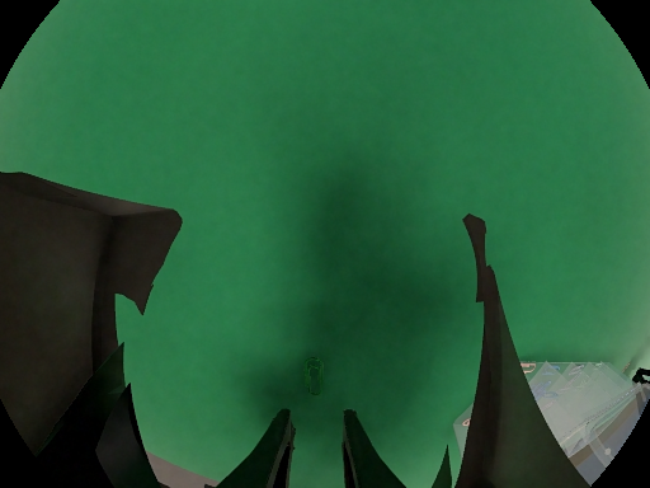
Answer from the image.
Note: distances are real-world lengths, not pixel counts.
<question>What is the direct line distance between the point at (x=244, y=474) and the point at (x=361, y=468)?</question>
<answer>I'd say 3.4 cm.</answer>
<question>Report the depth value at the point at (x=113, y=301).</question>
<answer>Close to 1.4 cm.</answer>
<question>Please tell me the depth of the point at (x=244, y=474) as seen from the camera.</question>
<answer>Around 4.6 cm.</answer>
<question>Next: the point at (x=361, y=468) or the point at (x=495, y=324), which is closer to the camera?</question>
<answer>The point at (x=495, y=324), by the look of it.</answer>
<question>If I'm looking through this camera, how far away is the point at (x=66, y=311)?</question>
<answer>Somewhere near 1.0 cm.</answer>
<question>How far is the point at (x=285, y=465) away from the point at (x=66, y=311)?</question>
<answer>Close to 10.2 cm.</answer>
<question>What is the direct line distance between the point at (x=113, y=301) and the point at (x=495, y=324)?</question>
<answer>I get 2.8 cm.</answer>
